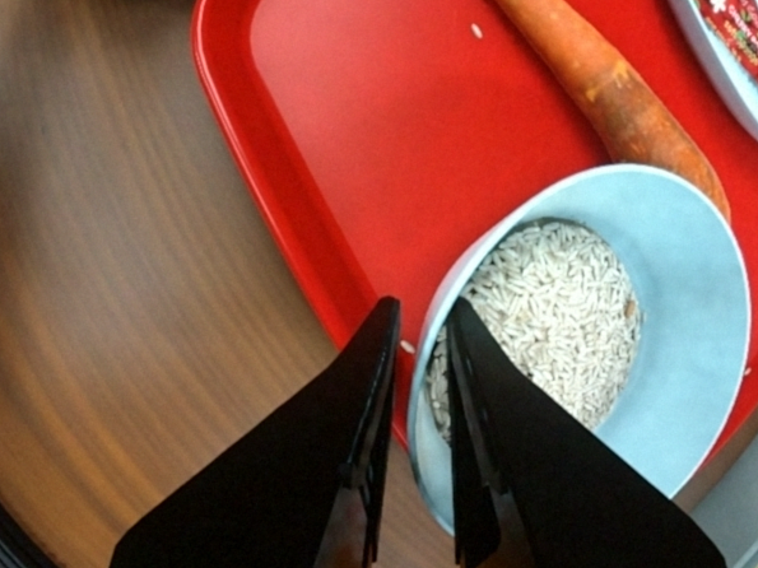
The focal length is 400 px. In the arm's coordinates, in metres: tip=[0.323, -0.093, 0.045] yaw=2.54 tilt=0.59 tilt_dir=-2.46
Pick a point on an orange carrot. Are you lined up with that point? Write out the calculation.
Orange carrot: at (547, 26)
Going straight down, the gripper lands at: (404, 295)
Error right in the picture ≈ 0.044 m
Error up in the picture ≈ 0.091 m
Picture right, in the arm's axes = (cos(yaw), sin(yaw)) = (cos(2.54), sin(2.54)) = (-0.824, 0.566)
Picture up, in the arm's axes = (-sin(yaw), cos(yaw)) = (-0.566, -0.824)
Move = error right × picture right + error up × picture up = 0.044 × (-0.824, 0.566) + 0.091 × (-0.566, -0.824) = (-0.088, -0.050) m
New position = tip + move = (0.323, -0.093) + (-0.088, -0.050) = (0.235, -0.143) m
Length of the move = √((-0.088)² + (-0.050)²) = 0.101 m
Lined up (within 0.02 m)? 0.101 ≥ 0.02, so no
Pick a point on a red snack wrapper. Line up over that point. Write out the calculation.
Red snack wrapper: at (736, 27)
Going straight down, the gripper lands at: (404, 295)
Error right in the picture ≈ 0.179 m
Error up in the picture ≈ 0.137 m
Picture right, in the arm's axes = (cos(yaw), sin(yaw)) = (cos(2.54), sin(2.54)) = (-0.824, 0.566)
Picture up, in the arm's axes = (-sin(yaw), cos(yaw)) = (-0.566, -0.824)
Move = error right × picture right + error up × picture up = 0.179 × (-0.824, 0.566) + 0.137 × (-0.566, -0.824) = (-0.225, -0.012) m
New position = tip + move = (0.323, -0.093) + (-0.225, -0.012) = (0.098, -0.105) m
Length of the move = √((-0.225)² + (-0.012)²) = 0.225 m
Already lined up (within 0.02 m)? 0.225 ≥ 0.02, so no
